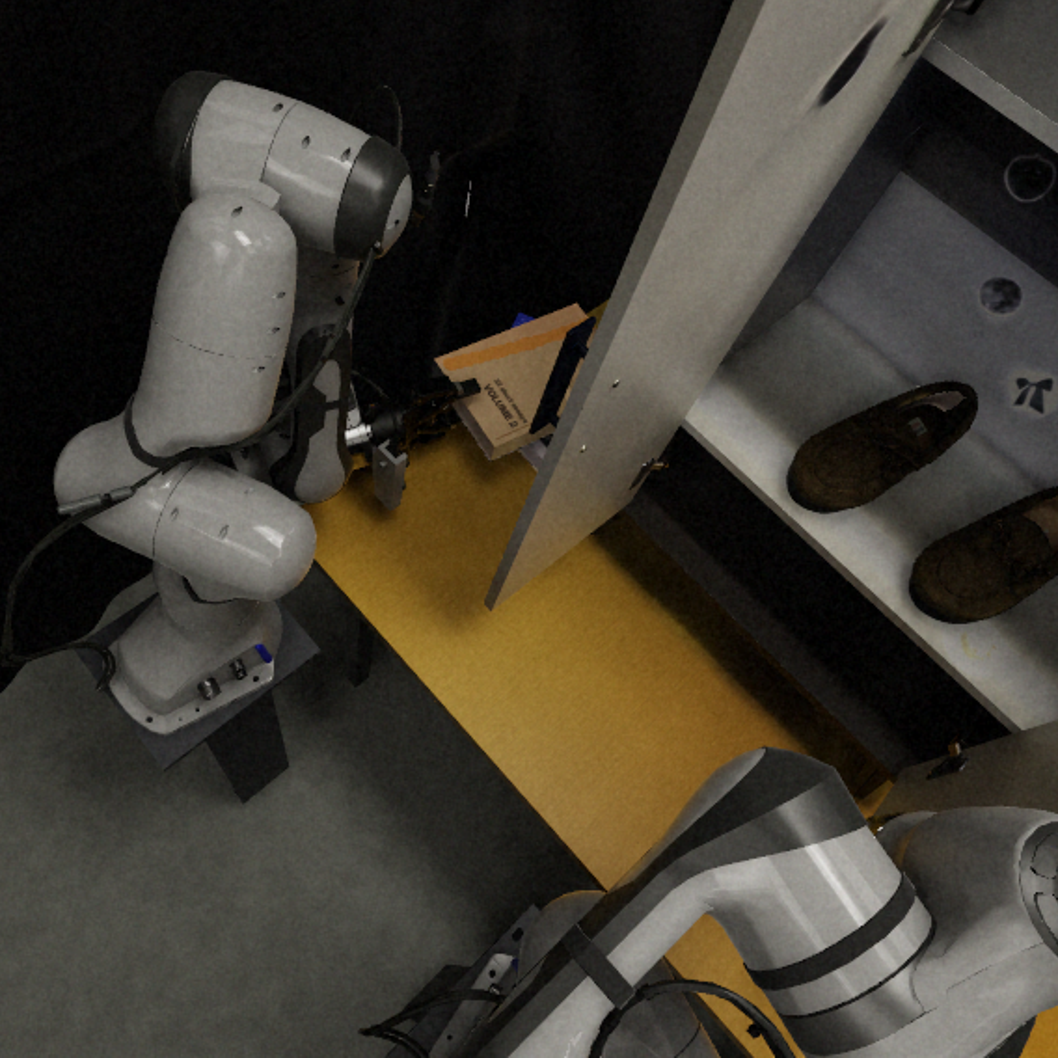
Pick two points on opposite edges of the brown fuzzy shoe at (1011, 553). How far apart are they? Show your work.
Actual size ~ 9.5 cm
Edges: (992, 513), (1030, 593)
Size in pixels = sqrt((1030 - 992)**2 + (593 - 513)**2) = 89 px
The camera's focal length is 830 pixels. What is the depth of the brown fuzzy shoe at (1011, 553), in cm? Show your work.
Distance = focal length * actual size / size in pixels = 830 * 9.5 / 89 = 88.6 cm
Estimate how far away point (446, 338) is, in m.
2.013
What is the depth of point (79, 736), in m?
1.710
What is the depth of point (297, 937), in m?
1.606
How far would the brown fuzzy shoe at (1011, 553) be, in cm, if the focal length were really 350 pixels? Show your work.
Distance = focal length * actual size / size in pixels = 350 * 9.5 / 89 = 37.4 cm
